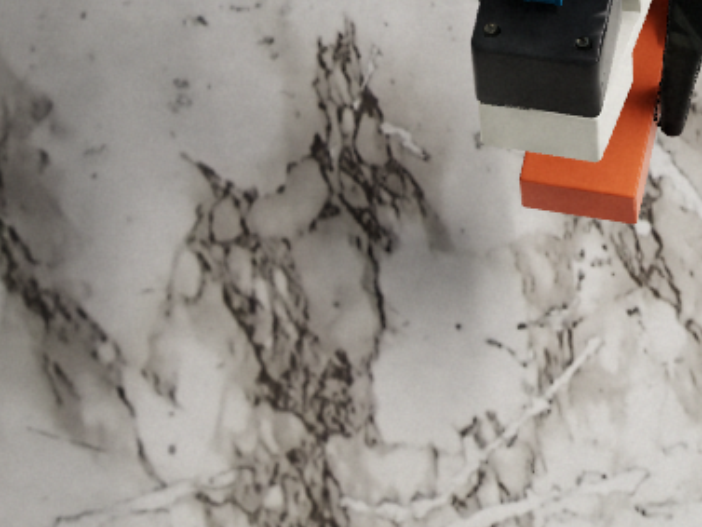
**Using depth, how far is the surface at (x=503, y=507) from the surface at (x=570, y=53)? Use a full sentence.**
Measured in 3D, the distance from the surface at (x=503, y=507) to the surface at (x=570, y=53) is 0.20m.

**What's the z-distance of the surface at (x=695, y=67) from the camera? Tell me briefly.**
The camera depth at the surface at (x=695, y=67) is 1.56m.

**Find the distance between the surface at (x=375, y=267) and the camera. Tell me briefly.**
The depth of the surface at (x=375, y=267) is 1.64m.

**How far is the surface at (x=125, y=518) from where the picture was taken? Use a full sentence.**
The z-distance from the camera to the surface at (x=125, y=518) is 1.61m.

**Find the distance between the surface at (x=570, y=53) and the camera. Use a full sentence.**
From the viewpoint of this photo, the surface at (x=570, y=53) is 1.44m away.

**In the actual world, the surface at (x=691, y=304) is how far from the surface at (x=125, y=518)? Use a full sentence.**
The distance of the surface at (x=691, y=304) from the surface at (x=125, y=518) is about 0.16m.

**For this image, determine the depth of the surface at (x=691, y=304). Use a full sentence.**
The distance from the camera to the surface at (x=691, y=304) is 1.63m.

